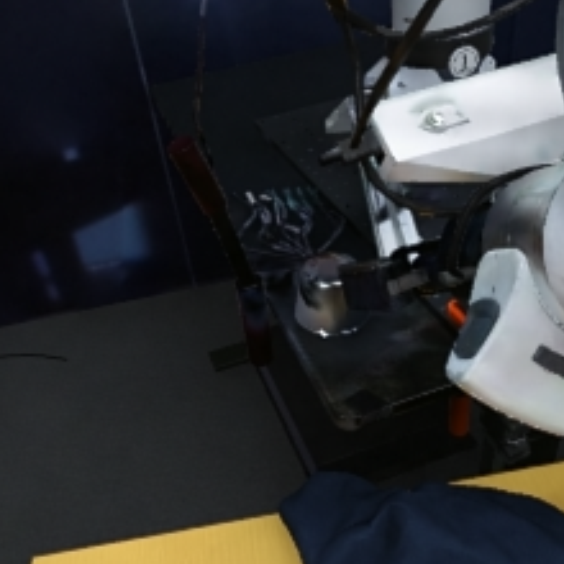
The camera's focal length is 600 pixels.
When you look at this photo, can you tell me which of the two, the point at (290, 472) or the point at (91, 232), is positioned farther away from the camera that took it? -> the point at (91, 232)
camera to the point at (288, 260) distance pls
[meters] -> approximately 0.72 metres
Between the point at (278, 288) and the point at (111, 488), what's closest to the camera? -> the point at (278, 288)
what depth is the point at (34, 124) at
[meters] -> approximately 1.56 metres
Need depth of the point at (537, 37) from the camera. [meters] -> approximately 1.74 metres
